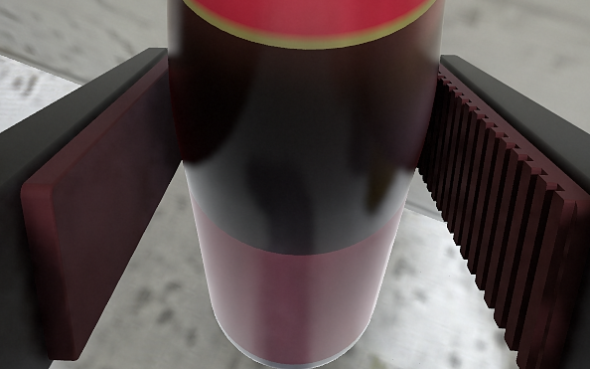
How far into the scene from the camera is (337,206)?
9.8 centimetres

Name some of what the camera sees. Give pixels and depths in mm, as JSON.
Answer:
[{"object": "sauce bottle", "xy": [351, 40], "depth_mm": 72}]

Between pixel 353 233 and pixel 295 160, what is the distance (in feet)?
0.089

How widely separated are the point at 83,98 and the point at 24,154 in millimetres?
22

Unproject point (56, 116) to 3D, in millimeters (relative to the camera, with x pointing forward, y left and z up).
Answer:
(72, 30, 9)

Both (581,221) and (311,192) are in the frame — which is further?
(311,192)

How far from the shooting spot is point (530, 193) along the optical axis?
64 mm

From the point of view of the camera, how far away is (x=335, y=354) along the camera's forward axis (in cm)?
17.1

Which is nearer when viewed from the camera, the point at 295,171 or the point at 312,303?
the point at 295,171

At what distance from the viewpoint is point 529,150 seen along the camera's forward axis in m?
0.068

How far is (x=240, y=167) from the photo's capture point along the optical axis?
91 mm

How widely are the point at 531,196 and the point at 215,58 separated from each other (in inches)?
1.72

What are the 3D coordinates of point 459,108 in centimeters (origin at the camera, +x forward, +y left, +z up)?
(9.0, -2.6, 1.2)

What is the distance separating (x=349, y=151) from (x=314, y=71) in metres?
0.017

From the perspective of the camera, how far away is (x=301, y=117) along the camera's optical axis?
80 mm

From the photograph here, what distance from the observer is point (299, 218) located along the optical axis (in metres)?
0.099

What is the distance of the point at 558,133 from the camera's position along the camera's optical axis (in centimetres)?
7.1
